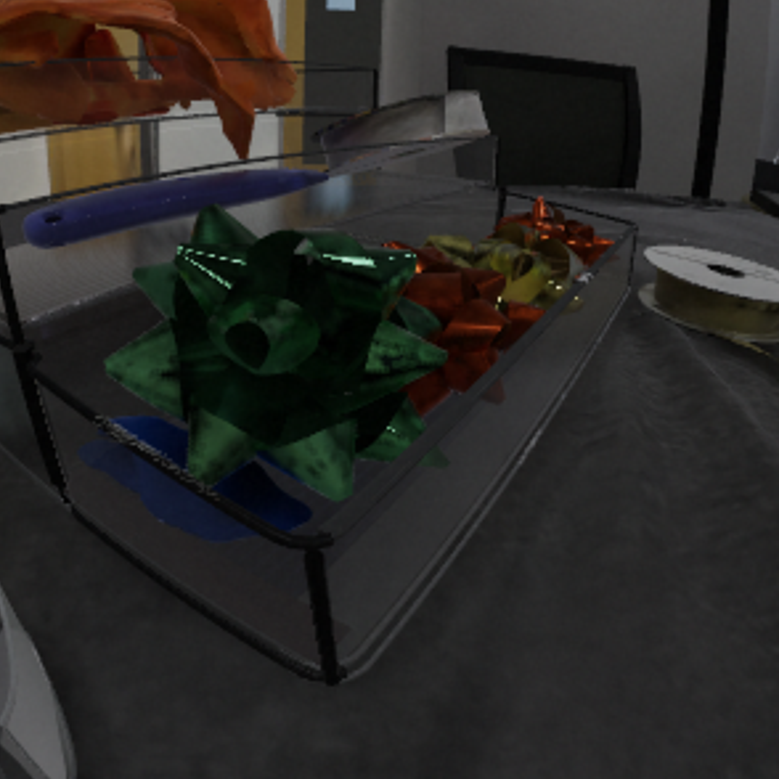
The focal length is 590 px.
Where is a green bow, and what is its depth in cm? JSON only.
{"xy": [329, 372], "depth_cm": 11.3}
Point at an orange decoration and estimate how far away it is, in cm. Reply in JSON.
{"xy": [11, 17], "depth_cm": 13.6}
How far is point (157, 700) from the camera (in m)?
0.074
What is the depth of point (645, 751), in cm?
6.7
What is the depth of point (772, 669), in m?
0.079
